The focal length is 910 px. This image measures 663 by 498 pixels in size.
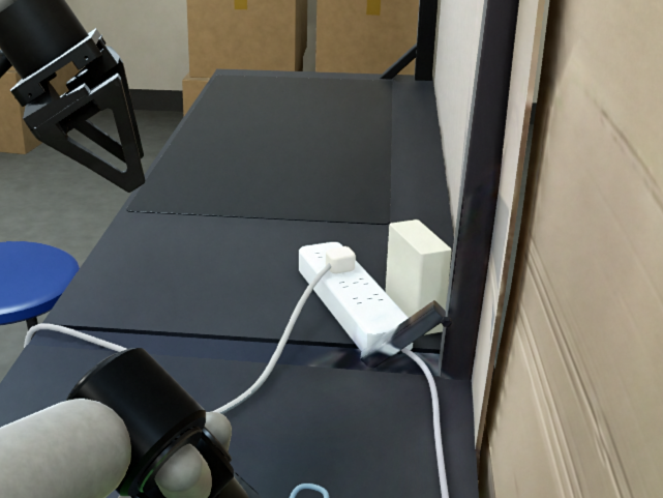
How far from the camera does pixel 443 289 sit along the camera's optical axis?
1.077 m

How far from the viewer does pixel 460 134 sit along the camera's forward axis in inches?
53.70

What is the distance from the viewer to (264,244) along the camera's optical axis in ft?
4.289

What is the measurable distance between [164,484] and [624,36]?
15.01 inches

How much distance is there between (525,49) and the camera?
77.1 centimetres

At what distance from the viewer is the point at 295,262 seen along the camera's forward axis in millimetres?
1260

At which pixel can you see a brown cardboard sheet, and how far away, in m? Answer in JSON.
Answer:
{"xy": [532, 4], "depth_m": 0.750}

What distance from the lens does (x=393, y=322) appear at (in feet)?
3.442

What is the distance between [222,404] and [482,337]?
0.279 meters

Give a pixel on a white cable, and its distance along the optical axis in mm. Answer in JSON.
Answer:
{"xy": [444, 490], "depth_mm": 825}

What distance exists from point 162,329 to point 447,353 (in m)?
0.341

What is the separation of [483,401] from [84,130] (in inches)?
17.62

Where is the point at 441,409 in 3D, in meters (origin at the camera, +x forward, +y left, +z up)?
(0.963, -0.114, -0.167)

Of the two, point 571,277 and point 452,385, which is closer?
point 571,277

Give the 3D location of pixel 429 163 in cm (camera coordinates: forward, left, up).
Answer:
(162.3, -17.3, 15.2)

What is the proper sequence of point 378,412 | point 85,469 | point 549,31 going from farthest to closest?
point 378,412
point 549,31
point 85,469

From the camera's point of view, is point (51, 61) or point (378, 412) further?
point (378, 412)

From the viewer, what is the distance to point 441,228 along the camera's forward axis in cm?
137.5

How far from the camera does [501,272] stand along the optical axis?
0.832m

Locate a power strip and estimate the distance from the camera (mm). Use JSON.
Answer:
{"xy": [366, 318], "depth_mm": 1056}
